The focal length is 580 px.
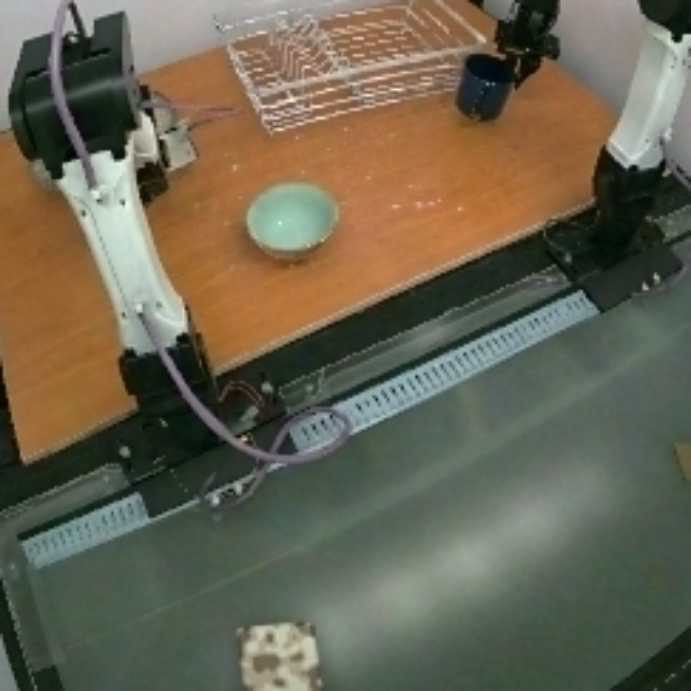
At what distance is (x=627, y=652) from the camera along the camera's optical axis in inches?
19.94

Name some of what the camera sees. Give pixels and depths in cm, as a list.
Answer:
- dark blue mug (487, 95): 83.7 cm
- light green bowl (285, 223): 78.4 cm

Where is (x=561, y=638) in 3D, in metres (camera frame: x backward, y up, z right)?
(-0.521, -0.303, 0.219)

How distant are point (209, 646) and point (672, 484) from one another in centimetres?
54.6

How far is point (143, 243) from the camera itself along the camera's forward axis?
0.450 metres

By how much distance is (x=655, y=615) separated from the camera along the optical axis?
52.4 centimetres

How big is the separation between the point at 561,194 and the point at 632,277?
0.178 metres

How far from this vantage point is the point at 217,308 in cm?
73.4

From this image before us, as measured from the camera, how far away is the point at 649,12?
486 millimetres

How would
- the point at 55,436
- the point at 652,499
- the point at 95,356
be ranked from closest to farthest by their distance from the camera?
the point at 652,499, the point at 55,436, the point at 95,356

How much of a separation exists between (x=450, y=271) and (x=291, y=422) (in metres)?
0.309

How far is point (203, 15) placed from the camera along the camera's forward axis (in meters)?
1.011

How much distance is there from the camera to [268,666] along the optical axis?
0.506 metres

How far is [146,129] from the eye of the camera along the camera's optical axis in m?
0.562

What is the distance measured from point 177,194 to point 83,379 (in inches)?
12.67

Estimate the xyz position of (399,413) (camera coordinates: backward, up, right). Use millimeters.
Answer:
(-658, -78, 61)

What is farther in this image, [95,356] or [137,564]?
[95,356]

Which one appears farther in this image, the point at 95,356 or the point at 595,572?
the point at 95,356
